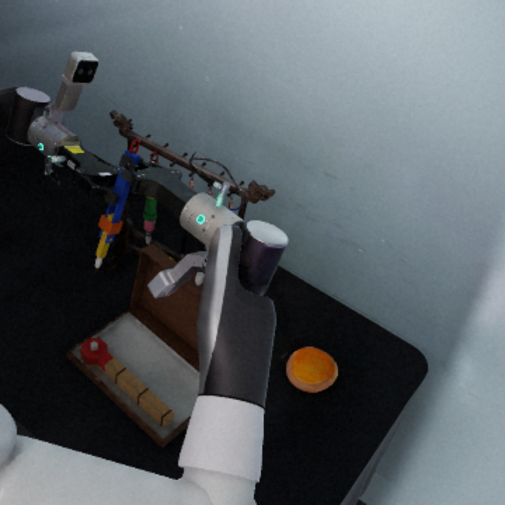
To grasp the round dish, what opening width is needed?
A) 0.6 feet
B) 0.2 feet
C) 1.1 feet
D) 0.3 feet
=> D
Which has more distance from the camera: the blue brush @ 114,226 or the round dish?
A) the round dish
B) the blue brush
=> A
camera to the flat wooden toy distance pls
A) 37.6 feet
B) 8.7 feet
C) 18.1 feet
D) 4.2 feet
=> D
